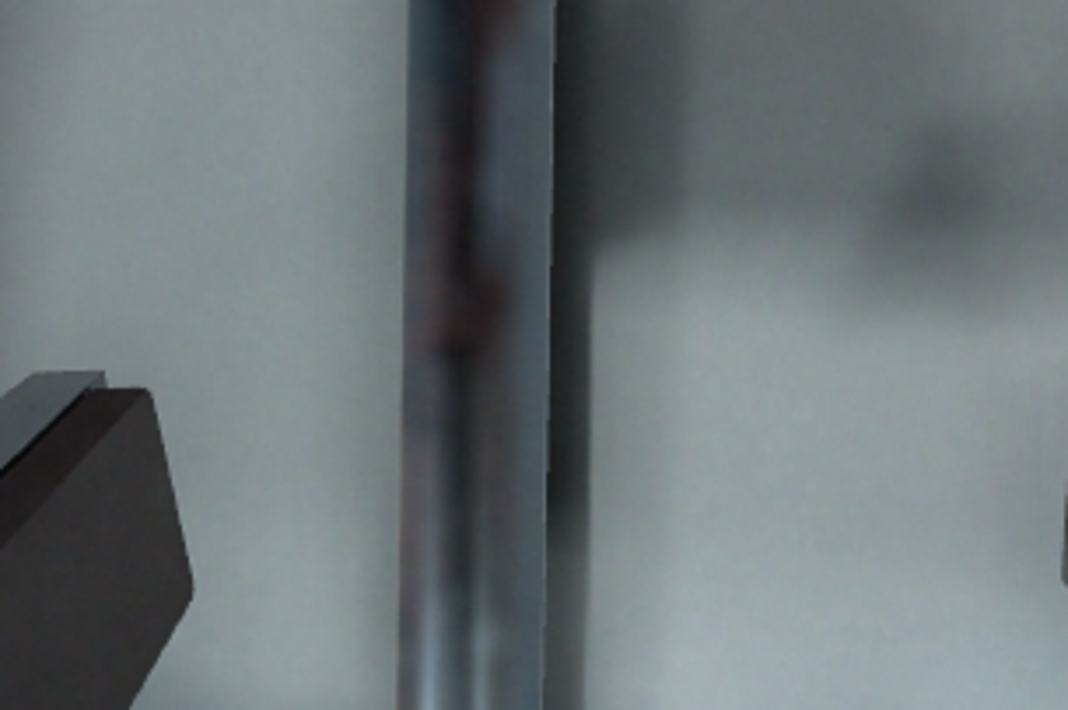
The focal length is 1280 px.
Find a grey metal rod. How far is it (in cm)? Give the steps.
Pixel: (491, 110)
Edge pixels: (399, 533), (545, 536)
Size in pixels = √((545 − 399)² + (536 − 533)²) = 146 px
Actual size ≈ 1.2 cm
Distance = focal length × actual size ÷ size in pixels = 1280 × 1.2 ÷ 146 = 10.5 cm
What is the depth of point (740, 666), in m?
0.111
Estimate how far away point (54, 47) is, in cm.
12.5
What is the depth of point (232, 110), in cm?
12.1
